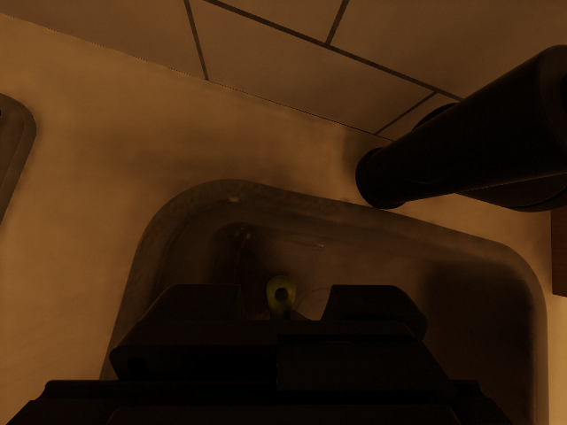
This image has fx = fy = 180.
- In terms of distance to the camera, which is greater: the spot at pixel x=160, y=111 or the spot at pixel x=520, y=342?
- the spot at pixel x=520, y=342
- How much distance separates the camera from the spot at pixel x=130, y=232? (Unit: centimetres)
- ~7.9 centimetres
- Give me the depth of the spot at pixel x=394, y=165. (Unit: centimetres)
- ~7.9 centimetres
- The spot at pixel x=179, y=393 is how far from the camera? (Unit: centimetres)
- ~3.2 centimetres
